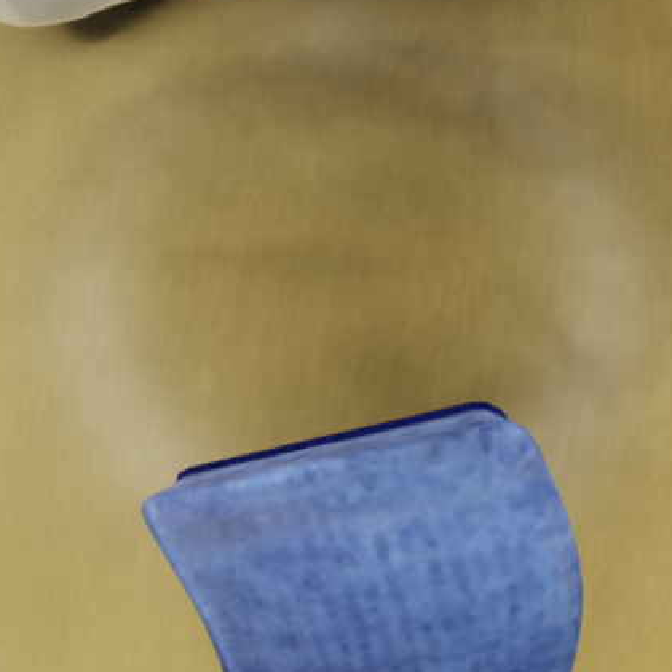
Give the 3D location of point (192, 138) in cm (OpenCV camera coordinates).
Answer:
(-6.1, -8.8, 18.2)

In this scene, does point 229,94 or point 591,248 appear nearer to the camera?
point 591,248

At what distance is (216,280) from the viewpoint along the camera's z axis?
6.82 inches

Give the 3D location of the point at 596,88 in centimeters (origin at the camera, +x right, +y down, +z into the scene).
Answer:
(11.7, -11.9, 16.8)

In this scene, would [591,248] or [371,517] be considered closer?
[371,517]

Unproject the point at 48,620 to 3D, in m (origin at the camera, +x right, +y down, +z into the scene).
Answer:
(-0.147, 0.135, 0.166)

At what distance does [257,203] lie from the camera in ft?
0.57

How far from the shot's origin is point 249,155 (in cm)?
17.8

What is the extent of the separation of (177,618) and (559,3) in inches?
13.54

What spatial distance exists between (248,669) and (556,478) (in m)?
0.14

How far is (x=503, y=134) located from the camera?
0.17 meters

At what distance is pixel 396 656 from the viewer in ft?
0.18

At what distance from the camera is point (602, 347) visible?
15.7cm

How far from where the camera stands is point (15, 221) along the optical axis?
18.9 cm

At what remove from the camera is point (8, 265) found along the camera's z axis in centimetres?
18.6

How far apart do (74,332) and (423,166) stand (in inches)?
6.29

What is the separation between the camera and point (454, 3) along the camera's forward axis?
17.9cm

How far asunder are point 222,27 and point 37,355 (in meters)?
0.18

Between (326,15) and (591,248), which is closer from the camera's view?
(591,248)

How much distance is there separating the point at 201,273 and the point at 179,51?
0.12 metres

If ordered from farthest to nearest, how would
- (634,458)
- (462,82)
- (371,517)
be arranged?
(462,82) > (634,458) > (371,517)

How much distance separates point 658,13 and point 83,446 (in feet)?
1.21

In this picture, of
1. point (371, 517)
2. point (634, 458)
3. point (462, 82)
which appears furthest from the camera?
point (462, 82)
